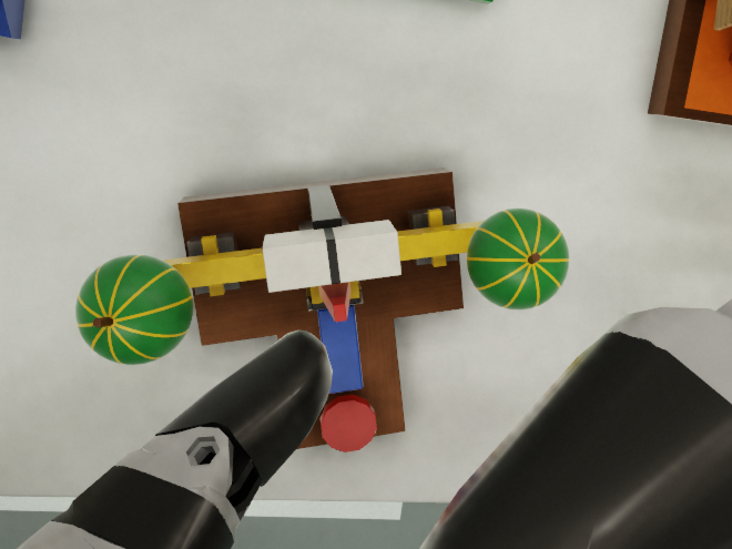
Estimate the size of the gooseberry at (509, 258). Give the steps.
True size ≈ 3.9 cm
Endpoints: (467, 258), (569, 258)
Size in the image = 569 - 467 = 102 px
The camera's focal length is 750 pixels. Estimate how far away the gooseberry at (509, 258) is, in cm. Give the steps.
Depth = focal length × true size / size in the image = 750 × 3.9 / 102 = 28.7 cm
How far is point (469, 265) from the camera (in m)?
0.288
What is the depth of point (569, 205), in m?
0.387
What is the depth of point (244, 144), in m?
0.353
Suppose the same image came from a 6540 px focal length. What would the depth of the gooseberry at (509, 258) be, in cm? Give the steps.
Depth = focal length × true size / size in the image = 6540 × 3.9 / 102 = 250.1 cm
